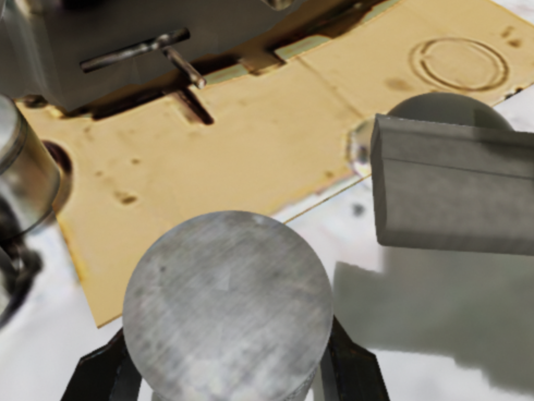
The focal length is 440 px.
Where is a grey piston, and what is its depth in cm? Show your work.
Pixel: (233, 313)
Endpoints: (122, 319), (333, 319)
Apparent size = 333 - 122 = 211 px
Actual size ≈ 5.2 cm
Depth = focal length * actual size / apparent size = 440 * 5.2 / 211 = 10.8 cm
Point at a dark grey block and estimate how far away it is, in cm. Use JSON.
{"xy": [507, 169], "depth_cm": 9.2}
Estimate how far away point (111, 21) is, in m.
0.23
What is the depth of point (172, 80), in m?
0.30
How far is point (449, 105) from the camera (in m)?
0.23
